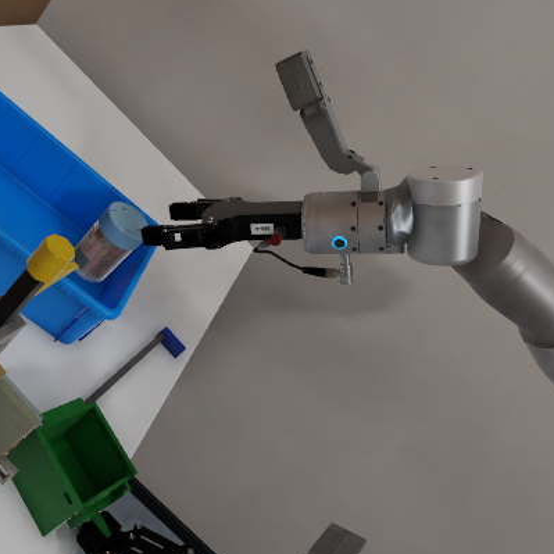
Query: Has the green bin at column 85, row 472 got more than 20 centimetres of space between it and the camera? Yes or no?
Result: Yes
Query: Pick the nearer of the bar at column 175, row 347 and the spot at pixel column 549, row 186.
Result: The bar at column 175, row 347
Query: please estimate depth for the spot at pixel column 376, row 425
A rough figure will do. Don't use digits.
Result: One hundred three centimetres
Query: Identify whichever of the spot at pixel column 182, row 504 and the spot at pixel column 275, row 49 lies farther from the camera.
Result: The spot at pixel column 182, row 504
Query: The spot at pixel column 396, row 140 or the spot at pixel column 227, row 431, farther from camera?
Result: The spot at pixel column 227, row 431
